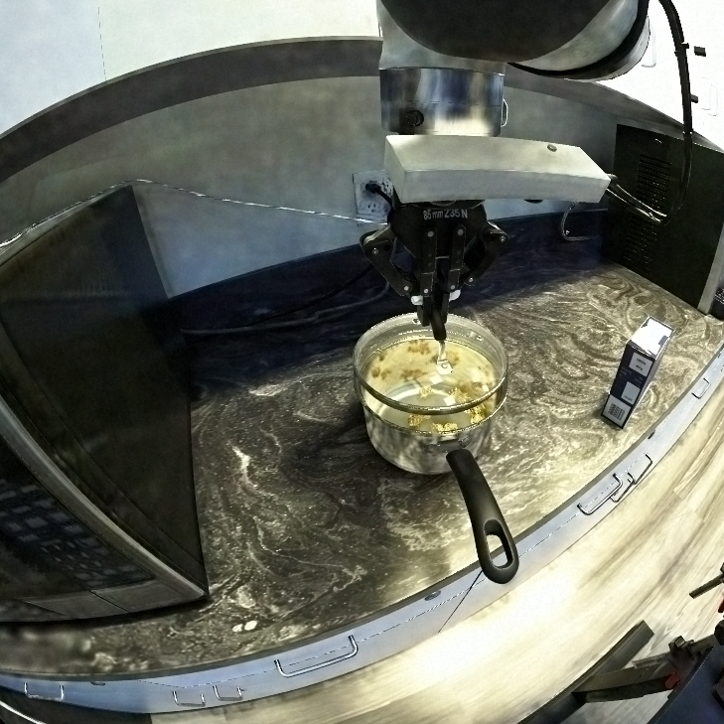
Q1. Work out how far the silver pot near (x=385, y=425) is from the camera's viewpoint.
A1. About 35.3 cm.

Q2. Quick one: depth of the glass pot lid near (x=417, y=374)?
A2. Approximately 32.9 cm.

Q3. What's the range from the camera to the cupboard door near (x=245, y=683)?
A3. The depth is 40.6 cm.

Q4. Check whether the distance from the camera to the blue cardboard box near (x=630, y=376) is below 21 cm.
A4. no

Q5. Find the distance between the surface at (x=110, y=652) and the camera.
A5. I'd estimate 21.9 cm.

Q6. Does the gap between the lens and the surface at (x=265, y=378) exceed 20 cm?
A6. yes

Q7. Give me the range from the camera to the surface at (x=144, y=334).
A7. Somewhere near 38.0 cm.

